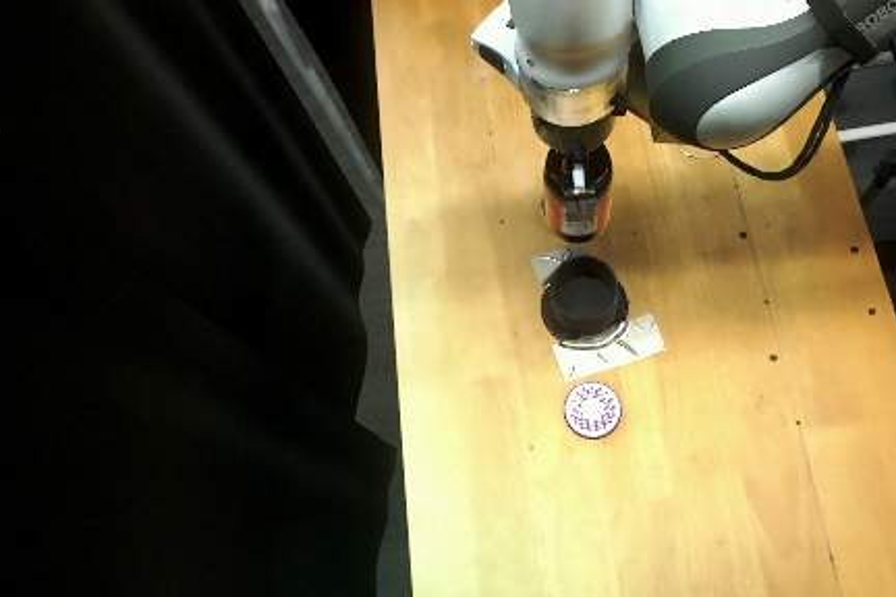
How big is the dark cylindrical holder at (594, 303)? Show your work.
True size ≈ 10.5 cm
Edges: (541, 317), (616, 280)
Size in the image = sqrt((616 - 541)^2 + (317 - 280)^2) = 84 px
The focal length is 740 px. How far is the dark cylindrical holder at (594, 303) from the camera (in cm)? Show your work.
Depth = focal length * true size / size in the image = 740 * 10.5 / 84 = 92.5 cm
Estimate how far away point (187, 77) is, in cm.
108.0
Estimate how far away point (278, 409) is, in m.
1.081
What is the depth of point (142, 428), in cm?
73.6
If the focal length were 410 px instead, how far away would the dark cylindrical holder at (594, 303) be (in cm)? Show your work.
Depth = focal length * true size / size in the image = 410 * 10.5 / 84 = 51.2 cm
